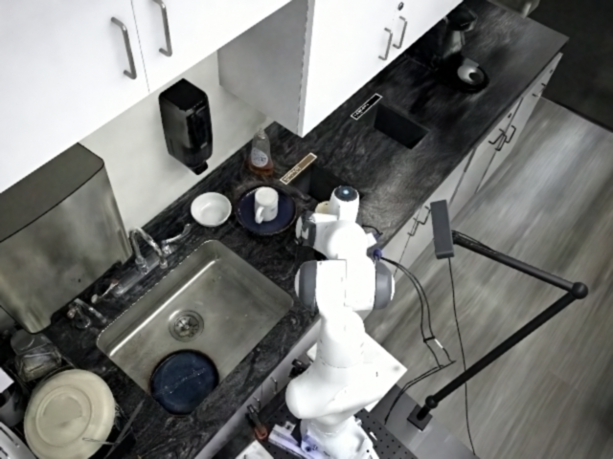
Range to the white bowl at <214, 206> in m? Leave out the unit.
Answer:
2.08
Which is more close to camera, the surface at <229, 315> or the wall cupboard door at <335, 68>?
Answer:
wall cupboard door at <335, 68>
What depth would a depth sensor at the camera report for the surface at <514, 398> in m? Leave out the unit.
Answer:
2.66
Camera distance of the coffee machine at <445, 50> in m? Leave out the unit.
Answer:
2.49
Guess how far the surface at <423, 160> is from the lens. Report lengths in m. Leave out the unit.
Answer:
2.30
Find the distance between the surface at <186, 345> and the camera. Report lengths in m. Leave out the unit.
Answer:
1.94
The white bowl at <214, 206> from the coffee machine at <445, 50>, distance in m? Leave out the unit.
Answer:
1.23
